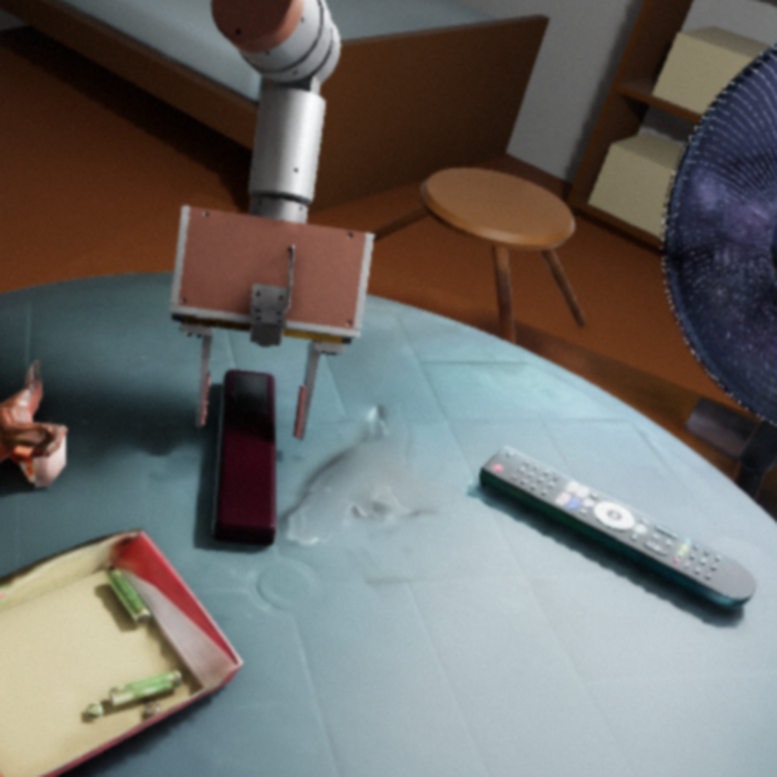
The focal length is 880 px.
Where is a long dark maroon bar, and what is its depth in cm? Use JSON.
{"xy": [249, 525], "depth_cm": 64.5}
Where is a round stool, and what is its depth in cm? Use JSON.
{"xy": [501, 211], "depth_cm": 180.8}
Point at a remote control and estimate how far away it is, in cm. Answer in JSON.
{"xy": [726, 587], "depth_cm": 66.7}
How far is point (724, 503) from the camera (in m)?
0.781
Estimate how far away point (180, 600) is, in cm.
57.8
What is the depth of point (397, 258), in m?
2.584
